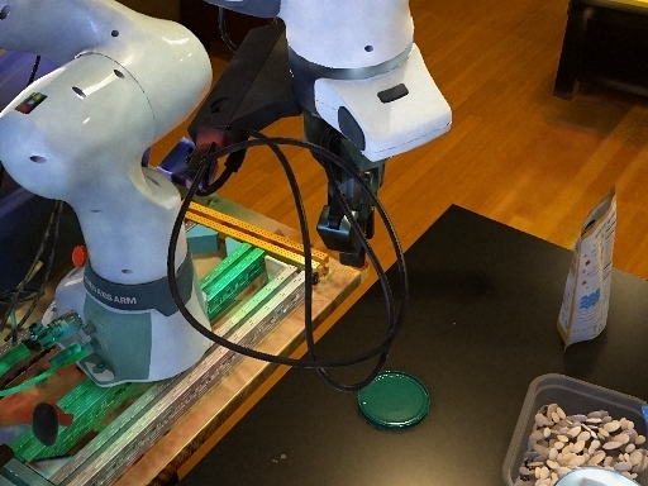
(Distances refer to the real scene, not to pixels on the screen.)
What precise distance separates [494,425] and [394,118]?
0.557 meters

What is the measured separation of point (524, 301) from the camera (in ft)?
3.781

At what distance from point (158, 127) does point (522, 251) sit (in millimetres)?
628

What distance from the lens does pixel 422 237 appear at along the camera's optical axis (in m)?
1.262

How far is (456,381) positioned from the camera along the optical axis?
1041 mm

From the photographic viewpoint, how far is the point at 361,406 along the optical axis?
100.0cm

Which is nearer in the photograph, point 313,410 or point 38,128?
point 38,128

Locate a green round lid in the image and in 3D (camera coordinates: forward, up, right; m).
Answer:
(401,411), at (0.996, -0.202, 0.093)

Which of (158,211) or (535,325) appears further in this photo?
(535,325)

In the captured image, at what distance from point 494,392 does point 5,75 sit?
88.8 cm

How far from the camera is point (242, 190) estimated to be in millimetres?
2617

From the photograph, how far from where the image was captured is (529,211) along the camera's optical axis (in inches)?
99.66

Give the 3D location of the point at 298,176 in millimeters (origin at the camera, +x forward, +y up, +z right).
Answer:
(2676, 213, -83)

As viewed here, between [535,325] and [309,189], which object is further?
[309,189]

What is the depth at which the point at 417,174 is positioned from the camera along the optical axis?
2.687 m

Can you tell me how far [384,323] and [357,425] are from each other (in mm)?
176

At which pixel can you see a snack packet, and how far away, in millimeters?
(592, 244), 992 millimeters

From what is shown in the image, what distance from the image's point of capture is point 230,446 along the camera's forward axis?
965 mm

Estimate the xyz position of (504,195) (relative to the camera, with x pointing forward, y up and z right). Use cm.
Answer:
(259.7, 14.8, 56.1)
